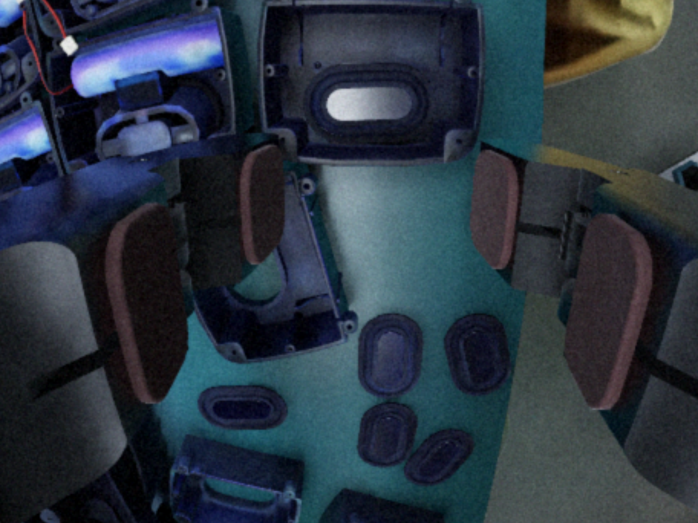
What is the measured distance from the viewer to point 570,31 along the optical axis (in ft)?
1.661

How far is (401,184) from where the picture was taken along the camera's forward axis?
0.198 m

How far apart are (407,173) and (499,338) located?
95 mm

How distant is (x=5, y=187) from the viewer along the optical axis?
17.7 cm

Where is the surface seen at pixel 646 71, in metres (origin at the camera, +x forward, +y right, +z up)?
(0.817, 0.619, 0.413)

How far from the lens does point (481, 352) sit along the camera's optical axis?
22.6 centimetres

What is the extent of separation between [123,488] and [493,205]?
0.797ft

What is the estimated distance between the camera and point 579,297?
7.6 cm

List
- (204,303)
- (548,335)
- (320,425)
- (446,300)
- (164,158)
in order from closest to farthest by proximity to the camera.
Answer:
(164,158) → (204,303) → (446,300) → (320,425) → (548,335)

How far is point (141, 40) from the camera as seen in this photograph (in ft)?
0.516

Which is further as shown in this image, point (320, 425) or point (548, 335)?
point (548, 335)

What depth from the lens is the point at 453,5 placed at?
0.141 m

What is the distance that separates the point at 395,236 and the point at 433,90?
6.5 centimetres

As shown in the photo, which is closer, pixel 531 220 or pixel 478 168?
pixel 531 220

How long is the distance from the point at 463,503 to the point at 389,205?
208 millimetres

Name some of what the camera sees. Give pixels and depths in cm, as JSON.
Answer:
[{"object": "dark oval membrane", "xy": [466, 344], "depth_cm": 22.5}]

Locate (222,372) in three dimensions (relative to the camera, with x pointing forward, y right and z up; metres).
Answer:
(0.241, -0.067, -0.058)

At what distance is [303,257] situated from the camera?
21.1cm
